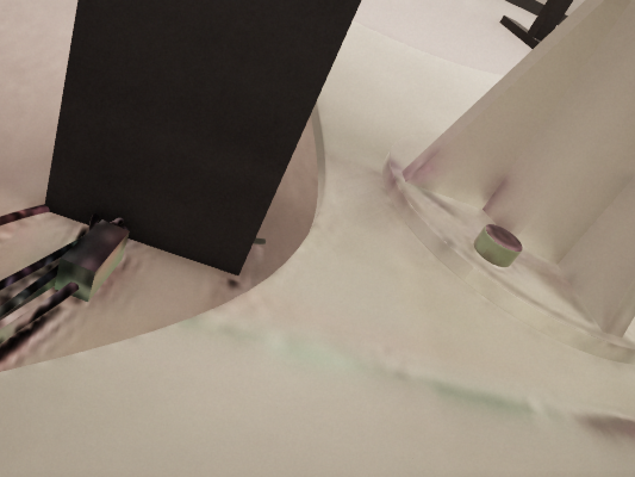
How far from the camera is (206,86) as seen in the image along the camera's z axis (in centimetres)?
31.4

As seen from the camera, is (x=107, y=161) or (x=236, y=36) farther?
(x=107, y=161)

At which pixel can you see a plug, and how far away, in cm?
(98, 259), 31.7 cm

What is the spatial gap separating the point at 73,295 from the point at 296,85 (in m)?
0.181

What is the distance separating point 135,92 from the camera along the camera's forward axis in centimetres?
31.7

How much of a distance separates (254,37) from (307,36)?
0.029 m

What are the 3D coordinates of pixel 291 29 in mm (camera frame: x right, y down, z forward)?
(-14, -114, 296)

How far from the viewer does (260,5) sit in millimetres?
289

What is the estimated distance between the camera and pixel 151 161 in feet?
1.122

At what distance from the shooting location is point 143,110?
32.3cm

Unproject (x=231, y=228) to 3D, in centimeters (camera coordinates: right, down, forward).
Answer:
(-5.9, -0.7, 37.0)

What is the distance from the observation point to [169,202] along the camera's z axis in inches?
14.13

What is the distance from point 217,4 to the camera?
289 millimetres

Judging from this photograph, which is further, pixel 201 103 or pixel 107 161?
pixel 107 161

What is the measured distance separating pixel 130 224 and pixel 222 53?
137 millimetres

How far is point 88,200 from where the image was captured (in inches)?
14.14

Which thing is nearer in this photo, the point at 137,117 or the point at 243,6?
the point at 243,6

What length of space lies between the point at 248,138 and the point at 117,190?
0.096 m
